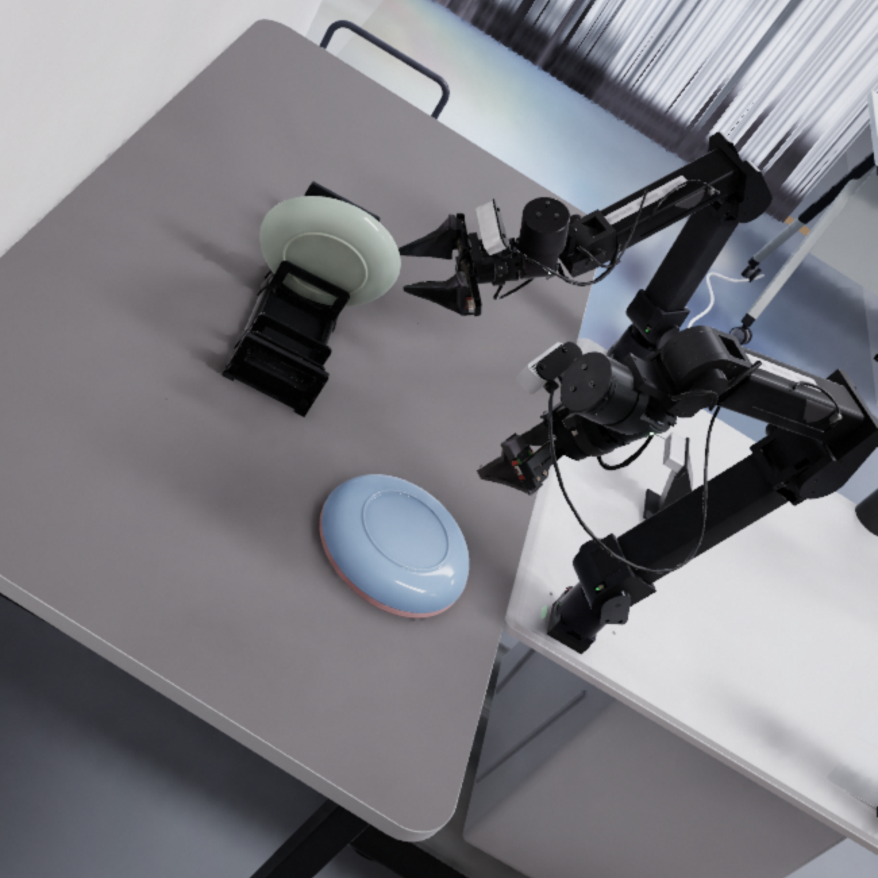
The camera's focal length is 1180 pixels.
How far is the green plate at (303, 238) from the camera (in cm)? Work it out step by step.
Real span ≈ 19.4 cm
Edge pixels: (265, 216), (397, 278)
Apparent span = √((397 − 265)² + (278 − 216)²) = 146 px
Distance from the camera = focal length × real span / apparent span = 1180 × 19.4 / 146 = 156.8 cm
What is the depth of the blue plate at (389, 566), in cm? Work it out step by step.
Real span ≈ 19.3 cm
Edge pixels: (339, 485), (454, 601)
Apparent span = √((454 − 339)² + (601 − 485)²) = 163 px
Distance from the camera = focal length × real span / apparent span = 1180 × 19.3 / 163 = 139.7 cm
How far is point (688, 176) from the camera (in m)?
1.594
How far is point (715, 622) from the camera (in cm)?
161.5
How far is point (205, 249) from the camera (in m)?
1.661
